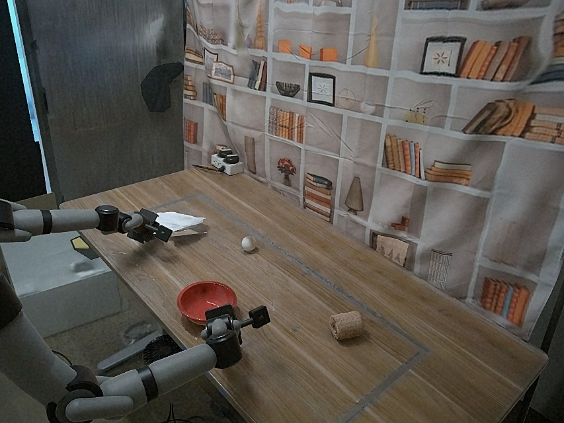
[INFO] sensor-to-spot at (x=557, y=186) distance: 1.17 metres
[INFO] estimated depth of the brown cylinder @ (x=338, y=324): 1.21 metres
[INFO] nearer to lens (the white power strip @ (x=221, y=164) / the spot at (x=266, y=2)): the spot at (x=266, y=2)
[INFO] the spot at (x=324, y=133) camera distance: 1.63 metres
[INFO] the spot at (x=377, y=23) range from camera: 1.37 metres
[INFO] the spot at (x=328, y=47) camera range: 1.52 metres
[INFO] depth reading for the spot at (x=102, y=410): 0.78 metres
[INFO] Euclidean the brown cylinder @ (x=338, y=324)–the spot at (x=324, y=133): 0.70 metres
